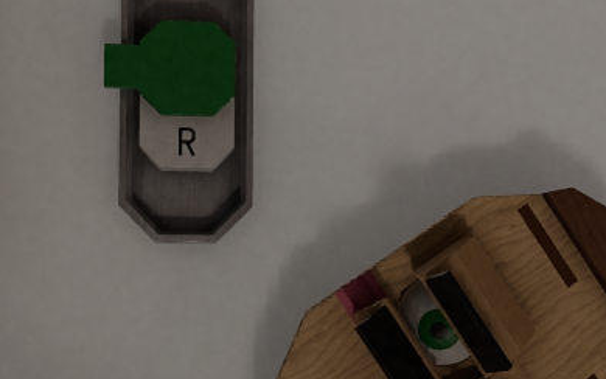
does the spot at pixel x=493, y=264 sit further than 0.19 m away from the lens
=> yes
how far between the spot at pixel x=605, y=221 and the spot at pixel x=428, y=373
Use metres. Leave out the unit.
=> 0.113
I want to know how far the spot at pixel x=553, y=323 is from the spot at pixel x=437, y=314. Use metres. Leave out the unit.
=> 0.063
